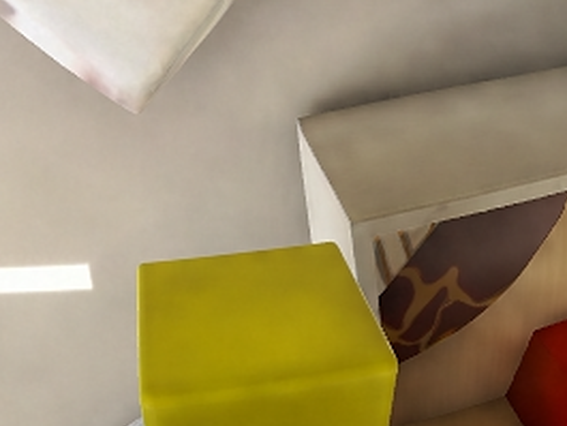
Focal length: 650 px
Prompt: how far the yellow block @ column 230, row 345 from the surface at column 456, row 394
Report lengths in inches.
Response: Approx. 7.1 in

Prompt: How far from the camera would you say the surface at column 73, row 28 is in inches?
Response: Approx. 4.5 in

Prompt: How much distance separates the camera from the yellow block @ column 230, row 345 in inches?
Response: Approx. 3.0 in

Prompt: What depth would a depth sensor at the camera report for the surface at column 244, row 332 in inches?
Response: Approx. 3.1 in

Prompt: Depth check: which is nearer the camera, the surface at column 456, row 394 or the surface at column 58, row 75?
Response: The surface at column 58, row 75

